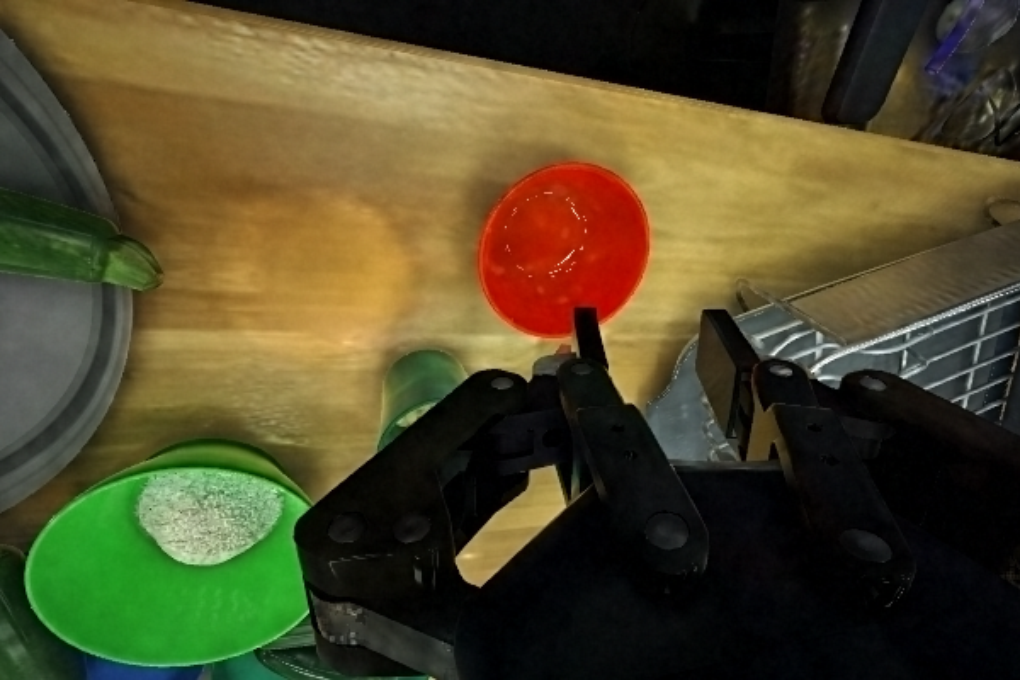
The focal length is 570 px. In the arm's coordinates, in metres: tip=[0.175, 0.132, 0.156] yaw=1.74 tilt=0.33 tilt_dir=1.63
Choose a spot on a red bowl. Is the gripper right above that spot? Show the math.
Red bowl: at (604, 243)
Going straight down, the gripper lands at: (504, 203)
Gap right in the picture ≈ 0.075 m
Gap up in the picture ≈ -0.040 m
Picture right, in the arm's axes = (cos(yaw), sin(yaw)) = (cos(1.74), sin(1.74)) = (-0.168, 0.986)
Picture up, in the arm's axes = (-sin(yaw), cos(yaw)) = (-0.986, -0.168)
Move = gap right · picture right + gap up · picture up = 0.075 · (-0.168, 0.986) + (-0.040) · (-0.986, -0.168) = (0.027, 0.081) m
Goal = tip + move = (0.175, 0.132) + (0.027, 0.081) = (0.202, 0.213) m
Distance to move = √(0.027² + 0.081²) = 0.085 m
Lined up (within 0.02 m)? 0.085 ≥ 0.02, so no
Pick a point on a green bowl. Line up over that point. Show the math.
Green bowl: at (104, 609)
Going straight down, the gripper lands at: (504, 203)
Gap right in the picture ≈ -0.267 m
Gap up in the picture ≈ -0.232 m
Picture right, in the arm's axes = (cos(yaw), sin(yaw)) = (cos(1.74), sin(1.74)) = (-0.168, 0.986)
Picture up, in the arm's axes = (-sin(yaw), cos(yaw)) = (-0.986, -0.168)
Move = gap right · picture right + gap up · picture up = -0.267 · (-0.168, 0.986) + (-0.232) · (-0.986, -0.168) = (0.274, -0.224) m
Goal = tip + move = (0.175, 0.132) + (0.274, -0.224) = (0.449, -0.092) m
Distance to move = √(0.274² + (-0.224)²) = 0.354 m
Lined up before the move (within 0.02 m)? 0.354 ≥ 0.02, so no
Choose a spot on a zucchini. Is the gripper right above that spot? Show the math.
Zucchini: at (82, 250)
Going straight down, the gripper lands at: (504, 203)
Gap right in the picture ≈ -0.208 m
Gap up in the picture ≈ -0.007 m
Picture right, in the arm's axes = (cos(yaw), sin(yaw)) = (cos(1.74), sin(1.74)) = (-0.168, 0.986)
Picture up, in the arm's axes = (-sin(yaw), cos(yaw)) = (-0.986, -0.168)
Move = gap right · picture right + gap up · picture up = -0.208 · (-0.168, 0.986) + (-0.007) · (-0.986, -0.168) = (0.042, -0.204) m
Goal = tip + move = (0.175, 0.132) + (0.042, -0.204) = (0.217, -0.072) m
Distance to move = √(0.042² + (-0.204)²) = 0.208 m
Lined up (within 0.02 m)? 0.208 ≥ 0.02, so no
